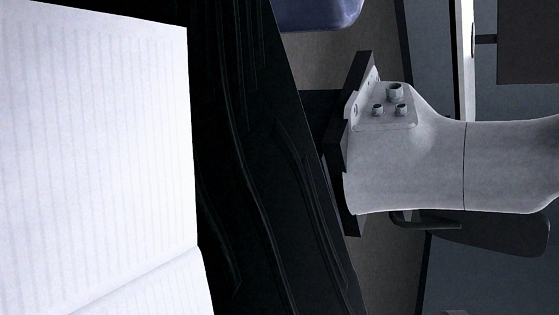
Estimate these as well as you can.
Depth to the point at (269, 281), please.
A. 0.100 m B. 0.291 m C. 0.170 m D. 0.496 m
D.

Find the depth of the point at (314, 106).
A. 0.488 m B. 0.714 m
B.

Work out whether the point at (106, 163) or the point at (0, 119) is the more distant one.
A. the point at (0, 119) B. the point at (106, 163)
B.

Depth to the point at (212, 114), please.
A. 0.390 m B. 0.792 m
A.

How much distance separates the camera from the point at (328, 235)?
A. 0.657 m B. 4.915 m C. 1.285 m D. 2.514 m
A.

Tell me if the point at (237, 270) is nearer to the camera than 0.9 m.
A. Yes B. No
A.

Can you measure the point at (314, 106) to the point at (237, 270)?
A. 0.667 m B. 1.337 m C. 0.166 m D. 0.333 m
D.

